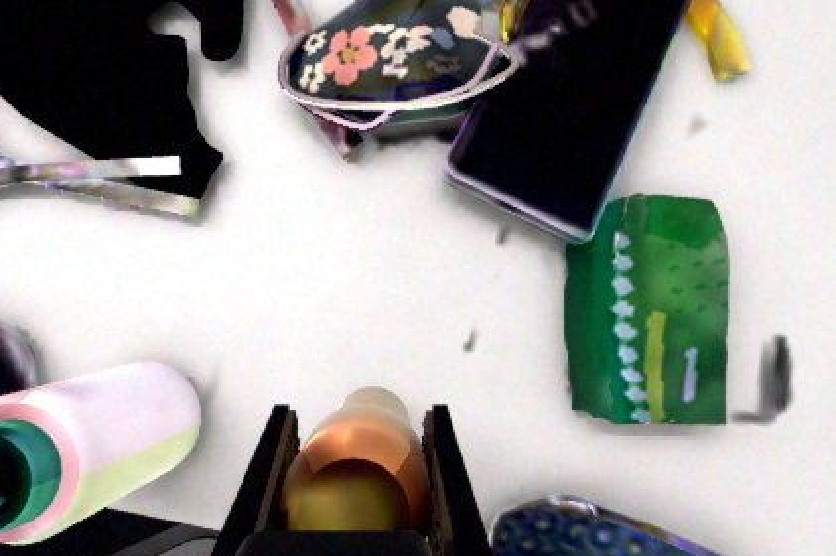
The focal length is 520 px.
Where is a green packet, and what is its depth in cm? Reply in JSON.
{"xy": [637, 373], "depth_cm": 23.7}
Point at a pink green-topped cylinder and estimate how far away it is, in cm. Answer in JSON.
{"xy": [44, 486], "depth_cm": 15.6}
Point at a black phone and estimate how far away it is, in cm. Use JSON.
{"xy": [574, 87], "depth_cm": 25.9}
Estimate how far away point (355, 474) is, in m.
0.115
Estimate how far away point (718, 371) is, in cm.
23.9
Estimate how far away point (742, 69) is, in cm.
27.6
